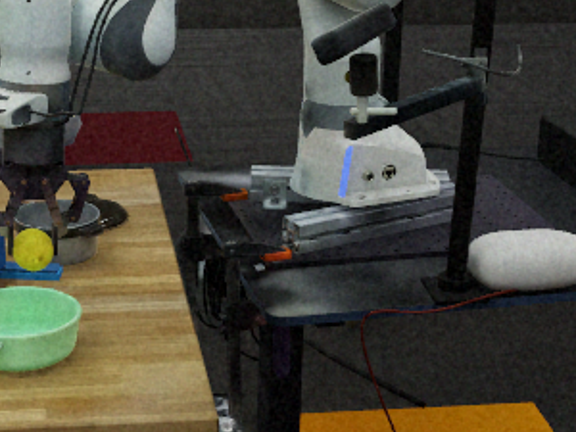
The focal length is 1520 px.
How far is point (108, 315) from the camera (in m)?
1.99
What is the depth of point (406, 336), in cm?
377.3
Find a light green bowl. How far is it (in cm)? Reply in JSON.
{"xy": [45, 321], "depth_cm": 193.4}
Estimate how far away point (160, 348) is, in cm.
189.5
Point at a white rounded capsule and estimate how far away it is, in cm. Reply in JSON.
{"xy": [553, 248], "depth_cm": 204.3}
